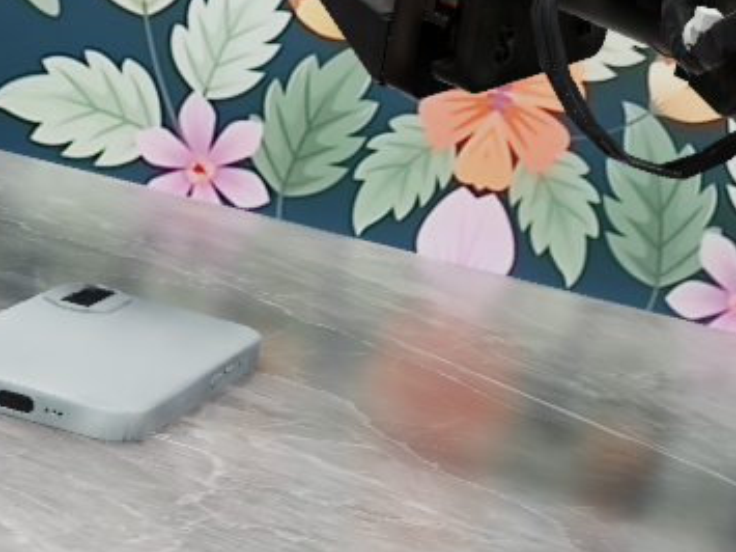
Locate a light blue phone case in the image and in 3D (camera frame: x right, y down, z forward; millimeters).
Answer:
(137, 351), at (-74, 24, 974)

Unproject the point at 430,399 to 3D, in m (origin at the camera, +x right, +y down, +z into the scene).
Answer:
(0.021, 0.042, 1.038)

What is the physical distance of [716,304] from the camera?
1307 millimetres

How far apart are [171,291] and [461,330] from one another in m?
0.12

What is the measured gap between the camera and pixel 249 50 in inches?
52.73

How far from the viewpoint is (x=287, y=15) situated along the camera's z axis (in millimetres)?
1334

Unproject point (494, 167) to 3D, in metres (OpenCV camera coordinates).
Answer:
(0.055, -0.047, 1.321)

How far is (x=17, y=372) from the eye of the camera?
3.012ft

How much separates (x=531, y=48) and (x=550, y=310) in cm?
40.2

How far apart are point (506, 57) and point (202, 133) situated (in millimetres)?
529

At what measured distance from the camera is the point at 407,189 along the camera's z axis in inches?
52.39

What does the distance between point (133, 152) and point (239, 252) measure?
0.508 feet

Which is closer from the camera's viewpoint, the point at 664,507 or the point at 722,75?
the point at 722,75

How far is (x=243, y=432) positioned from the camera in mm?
946

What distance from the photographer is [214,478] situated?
891 mm

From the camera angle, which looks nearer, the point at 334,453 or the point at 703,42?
the point at 703,42

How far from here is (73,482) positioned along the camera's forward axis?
85.7 centimetres
